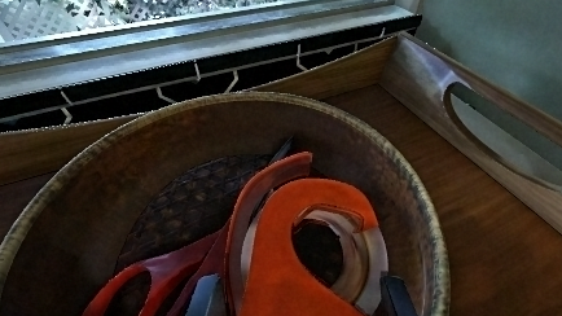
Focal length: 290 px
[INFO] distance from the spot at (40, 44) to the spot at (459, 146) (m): 0.546
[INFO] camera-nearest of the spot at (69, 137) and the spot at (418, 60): spot at (69, 137)
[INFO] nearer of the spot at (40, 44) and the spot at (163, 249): spot at (163, 249)
